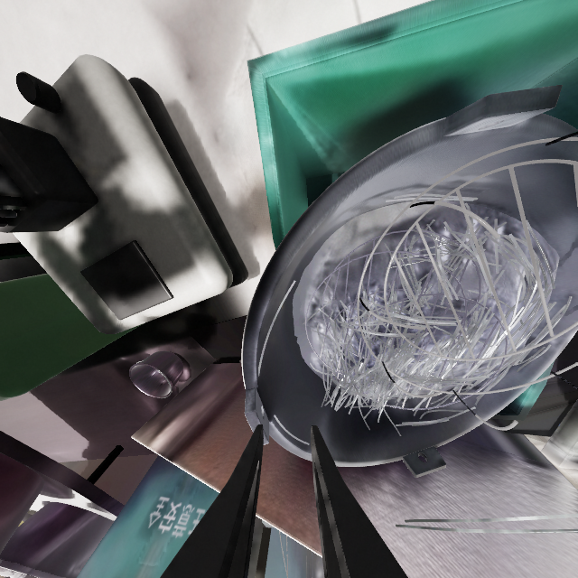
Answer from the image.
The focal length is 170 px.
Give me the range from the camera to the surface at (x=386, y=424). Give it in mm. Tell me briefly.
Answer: About 285 millimetres from the camera.
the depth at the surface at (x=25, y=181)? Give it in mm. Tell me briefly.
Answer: About 273 millimetres from the camera.
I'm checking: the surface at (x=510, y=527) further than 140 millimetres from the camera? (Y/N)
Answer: Y
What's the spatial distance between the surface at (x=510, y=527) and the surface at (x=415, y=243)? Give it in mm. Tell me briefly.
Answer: Estimated: 383 millimetres.
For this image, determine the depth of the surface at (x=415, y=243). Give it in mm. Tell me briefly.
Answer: Depth: 211 millimetres.
